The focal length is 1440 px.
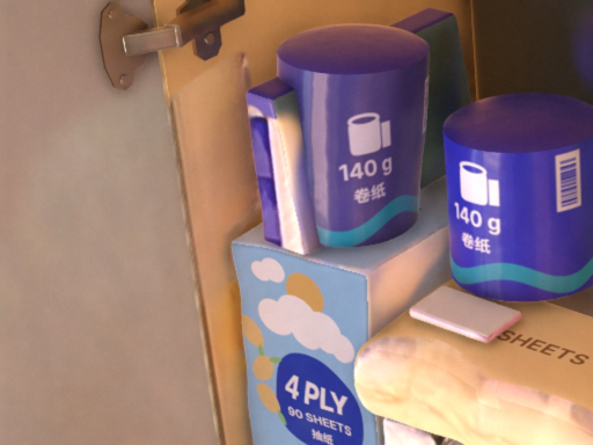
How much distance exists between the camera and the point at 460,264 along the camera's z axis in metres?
0.991

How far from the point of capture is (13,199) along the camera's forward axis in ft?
3.012

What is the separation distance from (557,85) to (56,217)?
1.399 feet

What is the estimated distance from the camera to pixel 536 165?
36.54 inches

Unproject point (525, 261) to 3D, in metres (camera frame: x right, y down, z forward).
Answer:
(0.152, 0.026, 0.959)

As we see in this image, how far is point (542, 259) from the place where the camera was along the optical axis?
0.958 meters

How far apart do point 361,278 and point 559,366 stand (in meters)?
0.145

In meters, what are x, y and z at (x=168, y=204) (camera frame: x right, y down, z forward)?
(-0.089, -0.012, 0.999)

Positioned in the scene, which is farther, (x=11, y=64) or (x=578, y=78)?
(x=578, y=78)

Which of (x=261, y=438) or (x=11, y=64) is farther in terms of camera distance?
(x=261, y=438)

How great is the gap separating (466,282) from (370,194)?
0.295ft

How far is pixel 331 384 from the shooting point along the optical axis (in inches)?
40.29

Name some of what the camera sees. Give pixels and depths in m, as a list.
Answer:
- slim purple white pack [283, 123]: 0.960 m
- small white slab [453, 311]: 0.965 m
- purple blue paper roll [361, 175]: 0.976 m

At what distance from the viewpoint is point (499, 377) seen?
905 mm

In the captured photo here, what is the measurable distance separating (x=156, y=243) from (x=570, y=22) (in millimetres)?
365

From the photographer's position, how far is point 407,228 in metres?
1.017

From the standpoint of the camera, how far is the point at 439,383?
0.936m
